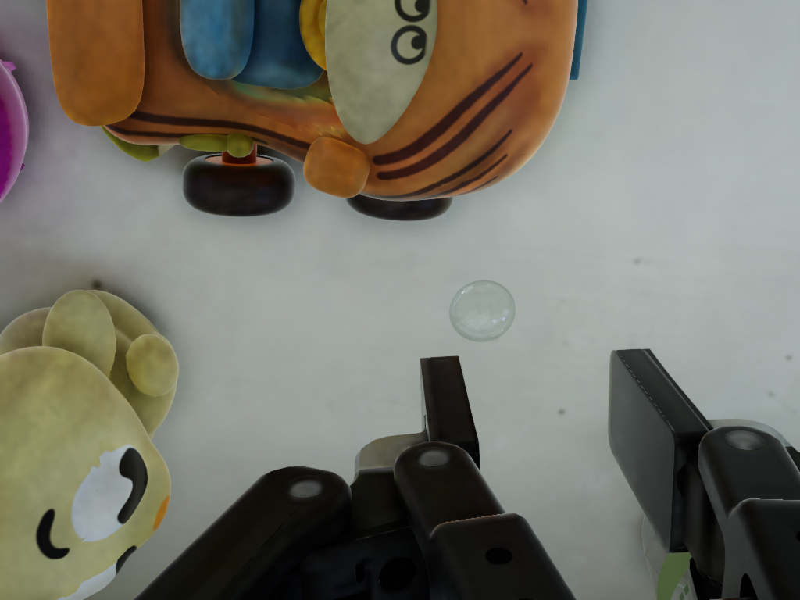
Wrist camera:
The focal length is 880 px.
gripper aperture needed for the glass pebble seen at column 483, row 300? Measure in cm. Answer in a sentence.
The physical width of the glass pebble seen at column 483, row 300 comes out to 1.9 centimetres.
